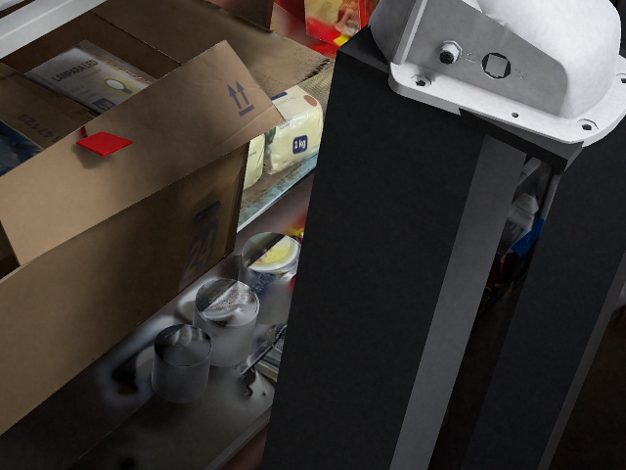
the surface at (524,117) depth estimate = 1.06 m
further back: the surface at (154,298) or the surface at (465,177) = the surface at (154,298)
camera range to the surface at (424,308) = 1.23 m
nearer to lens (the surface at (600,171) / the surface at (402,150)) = the surface at (402,150)
